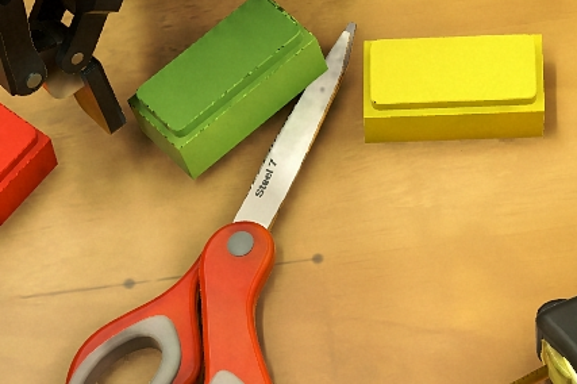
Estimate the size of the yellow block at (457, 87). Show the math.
Actual size ≈ 6.3 cm
Edges: (363, 91), (543, 85)
Size in pixels = √((543 − 363)² + (91 − 85)²) = 180 px
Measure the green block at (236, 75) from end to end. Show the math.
Actual size ≈ 6.6 cm
Edges: (154, 143), (299, 24)
Size in pixels = √((299 − 154)² + (143 − 24)²) = 188 px
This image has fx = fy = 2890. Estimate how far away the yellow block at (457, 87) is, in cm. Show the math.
Distance = focal length × actual size ÷ size in pixels = 2890 × 6.3 ÷ 180 = 101.2 cm
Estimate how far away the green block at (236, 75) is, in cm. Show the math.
Distance = focal length × actual size ÷ size in pixels = 2890 × 6.6 ÷ 188 = 101.5 cm
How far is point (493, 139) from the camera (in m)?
1.028
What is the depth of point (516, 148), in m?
1.026
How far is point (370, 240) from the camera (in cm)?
101.0
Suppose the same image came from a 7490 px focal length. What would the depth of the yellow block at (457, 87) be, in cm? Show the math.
Distance = focal length × actual size ÷ size in pixels = 7490 × 6.3 ÷ 180 = 262.1 cm
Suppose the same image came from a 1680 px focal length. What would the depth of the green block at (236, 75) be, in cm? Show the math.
Distance = focal length × actual size ÷ size in pixels = 1680 × 6.6 ÷ 188 = 59.0 cm
